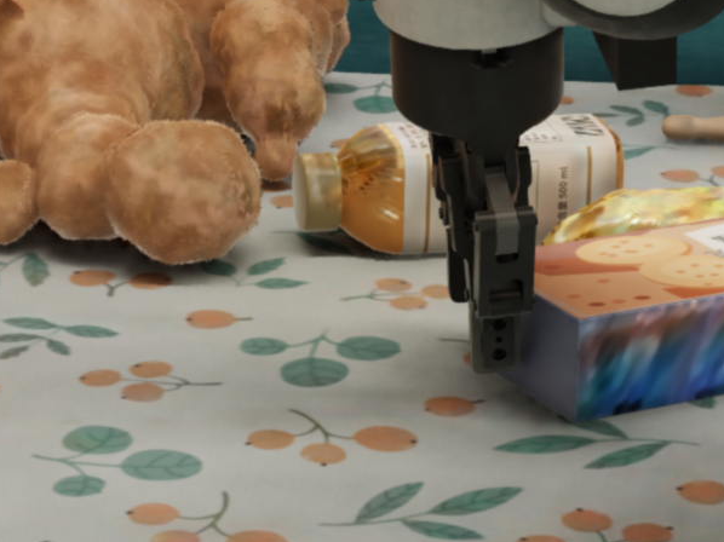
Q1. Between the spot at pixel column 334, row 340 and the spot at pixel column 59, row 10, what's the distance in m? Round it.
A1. 0.3 m.

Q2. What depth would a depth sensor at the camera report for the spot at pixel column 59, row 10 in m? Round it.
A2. 1.6 m.

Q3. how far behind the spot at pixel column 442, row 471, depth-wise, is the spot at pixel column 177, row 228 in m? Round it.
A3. 0.2 m.

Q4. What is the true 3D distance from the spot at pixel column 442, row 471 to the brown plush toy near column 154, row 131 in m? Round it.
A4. 0.3 m.

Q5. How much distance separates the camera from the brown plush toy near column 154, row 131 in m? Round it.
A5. 1.5 m.

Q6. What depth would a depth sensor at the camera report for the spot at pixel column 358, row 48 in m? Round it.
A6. 1.9 m.

